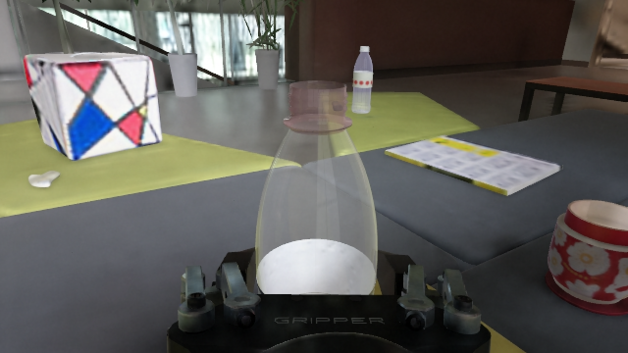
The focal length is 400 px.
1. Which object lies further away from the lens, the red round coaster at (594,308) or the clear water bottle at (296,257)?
the red round coaster
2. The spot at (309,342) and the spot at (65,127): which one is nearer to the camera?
the spot at (309,342)
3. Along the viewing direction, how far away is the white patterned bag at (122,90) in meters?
0.889 m
